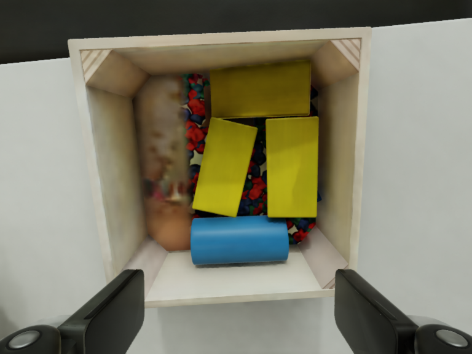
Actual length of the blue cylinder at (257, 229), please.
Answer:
roughly 0.060 meters
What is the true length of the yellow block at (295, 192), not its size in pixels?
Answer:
roughly 0.059 meters
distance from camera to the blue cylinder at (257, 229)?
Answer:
roughly 0.155 meters
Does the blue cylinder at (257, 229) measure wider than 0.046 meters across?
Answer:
no
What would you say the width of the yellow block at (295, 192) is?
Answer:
roughly 0.029 meters
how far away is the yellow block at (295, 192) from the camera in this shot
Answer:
roughly 0.150 meters
